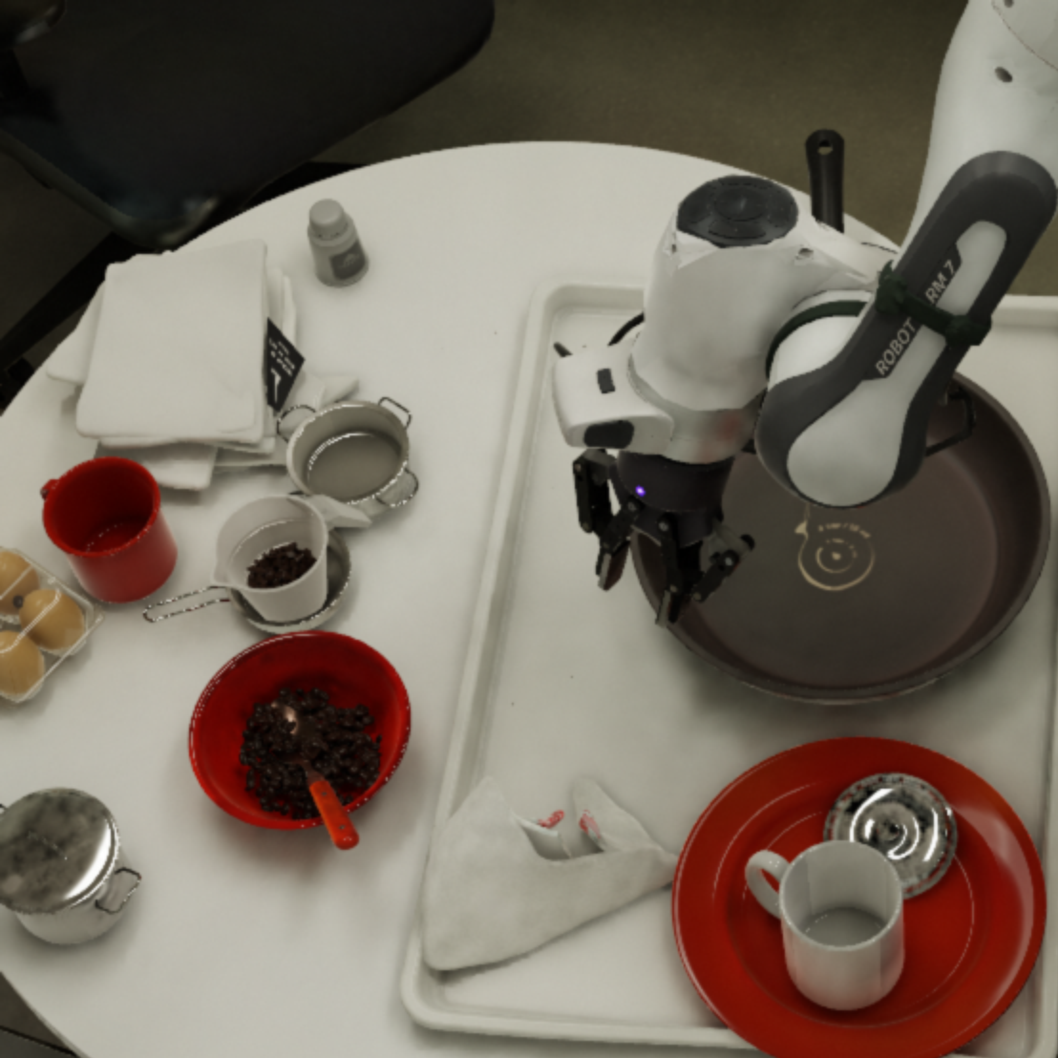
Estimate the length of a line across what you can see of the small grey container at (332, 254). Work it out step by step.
Physical span ≈ 4.3 cm
Edges: (313, 261), (362, 244)
Apparent span = √((362 − 313)² + (261 − 244)²) = 52 px
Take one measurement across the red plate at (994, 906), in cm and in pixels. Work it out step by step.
Physical span ≈ 25.9 cm
Edges: (670, 906), (1046, 906)
Apparent span = 1046 − 670 = 376 px
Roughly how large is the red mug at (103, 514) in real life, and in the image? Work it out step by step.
Physical span ≈ 11.3 cm
Edges: (86, 461), (132, 601)
Apparent span = √((132 − 86)² + (601 − 461)²) = 147 px
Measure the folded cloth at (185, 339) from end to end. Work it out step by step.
Physical span ≈ 13.6 cm
Edges: (93, 337), (263, 341)
Apparent span = √((263 − 93)² + (341 − 337)²) = 170 px
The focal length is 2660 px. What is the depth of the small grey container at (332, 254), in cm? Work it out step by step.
Depth = focal length × physical span / apparent span = 2660 × 4.3 / 52 = 220.0 cm
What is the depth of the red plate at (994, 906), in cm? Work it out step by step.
Depth = focal length × physical span / apparent span = 2660 × 25.9 / 376 = 183.2 cm
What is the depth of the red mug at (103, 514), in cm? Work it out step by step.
Depth = focal length × physical span / apparent span = 2660 × 11.3 / 147 = 204.5 cm
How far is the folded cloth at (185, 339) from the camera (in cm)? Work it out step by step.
Depth = focal length × physical span / apparent span = 2660 × 13.6 / 170 = 212.8 cm
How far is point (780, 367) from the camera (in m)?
1.579
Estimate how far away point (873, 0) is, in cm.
326.3
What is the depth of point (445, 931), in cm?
184.4
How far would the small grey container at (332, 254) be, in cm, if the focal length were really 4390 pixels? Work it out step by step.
Depth = focal length × physical span / apparent span = 4390 × 4.3 / 52 = 363.0 cm
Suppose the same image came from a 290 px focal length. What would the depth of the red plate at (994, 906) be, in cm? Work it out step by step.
Depth = focal length × physical span / apparent span = 290 × 25.9 / 376 = 20.0 cm
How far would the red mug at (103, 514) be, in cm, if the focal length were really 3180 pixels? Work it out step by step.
Depth = focal length × physical span / apparent span = 3180 × 11.3 / 147 = 244.4 cm
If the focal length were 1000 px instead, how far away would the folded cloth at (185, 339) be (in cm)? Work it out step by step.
Depth = focal length × physical span / apparent span = 1000 × 13.6 / 170 = 80.0 cm
